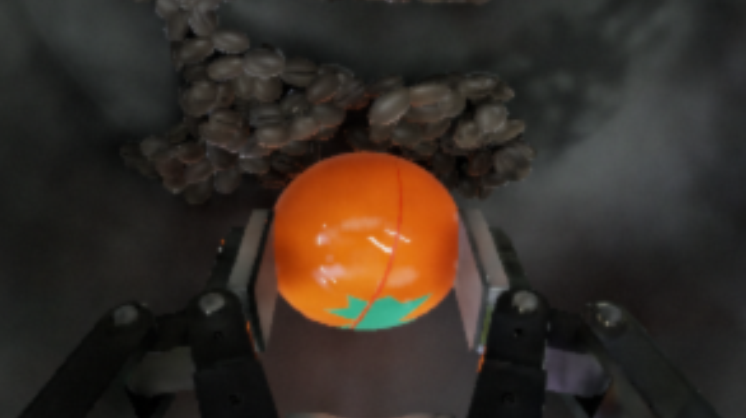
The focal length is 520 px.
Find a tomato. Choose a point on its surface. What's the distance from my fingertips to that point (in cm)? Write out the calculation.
Where the fingertips would meet: at (365, 231), depth ≈ 15.2 cm
Tomato: at (365, 238), depth ≈ 12.5 cm
Forward = object depth - fingertip depth = 12.5 - 15.2 = -2.7 cm
Right of the fingertips ≈ 0.0 cm
Down from the fingertips ≈ -0.3 cm
Total distance = √(forward² + right² + down²) = √((-2.7)² + 0.0² + (-0.3)²) = 2.7 cm
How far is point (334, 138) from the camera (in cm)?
15.7
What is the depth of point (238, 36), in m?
0.125
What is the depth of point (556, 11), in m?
0.124
